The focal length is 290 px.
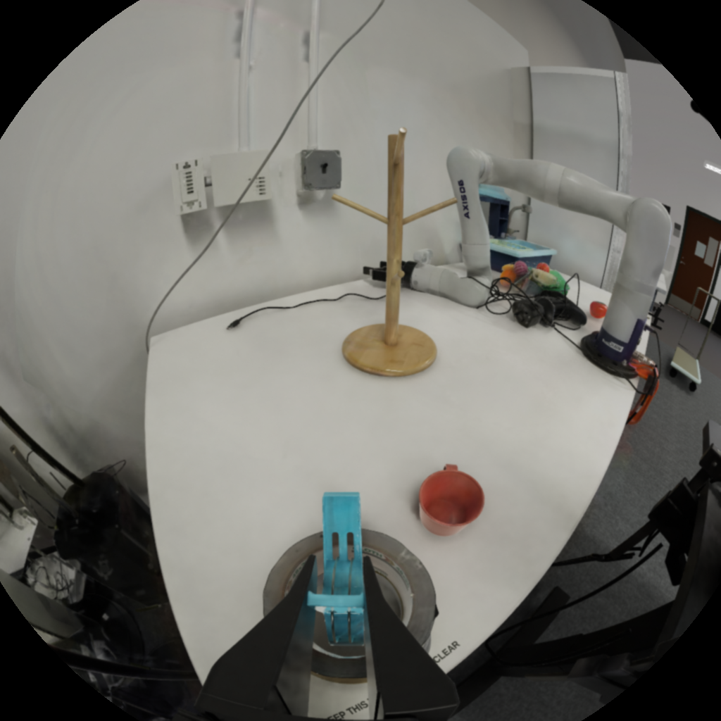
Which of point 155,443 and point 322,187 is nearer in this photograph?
point 155,443

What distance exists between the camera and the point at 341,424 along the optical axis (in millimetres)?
356

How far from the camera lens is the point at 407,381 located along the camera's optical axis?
0.428 meters

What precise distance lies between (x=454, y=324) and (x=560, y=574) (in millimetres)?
975

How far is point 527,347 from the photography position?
0.513m

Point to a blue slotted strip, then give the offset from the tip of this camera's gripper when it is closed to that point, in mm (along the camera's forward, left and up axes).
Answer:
(345, 629), offset (6, 0, -61)

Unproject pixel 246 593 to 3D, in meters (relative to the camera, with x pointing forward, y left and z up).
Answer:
(0.177, 0.096, -0.196)

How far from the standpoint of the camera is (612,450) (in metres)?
0.281

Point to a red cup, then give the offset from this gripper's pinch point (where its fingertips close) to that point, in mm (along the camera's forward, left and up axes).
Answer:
[446, 516], offset (131, -90, -55)

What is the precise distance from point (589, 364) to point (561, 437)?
258 mm

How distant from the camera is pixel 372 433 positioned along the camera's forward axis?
0.342 metres

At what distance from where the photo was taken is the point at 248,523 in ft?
0.776

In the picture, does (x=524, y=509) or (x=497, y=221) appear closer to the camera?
(x=524, y=509)

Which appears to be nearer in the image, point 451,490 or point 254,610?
point 254,610

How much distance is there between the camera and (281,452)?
1.036ft

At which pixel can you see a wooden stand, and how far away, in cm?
[382,358], 45.5 cm

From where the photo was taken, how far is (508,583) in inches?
6.99

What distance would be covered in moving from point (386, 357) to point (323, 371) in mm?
102

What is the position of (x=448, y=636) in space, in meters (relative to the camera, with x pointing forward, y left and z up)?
(0.146, -0.068, -0.214)

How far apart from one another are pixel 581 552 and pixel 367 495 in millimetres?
1101
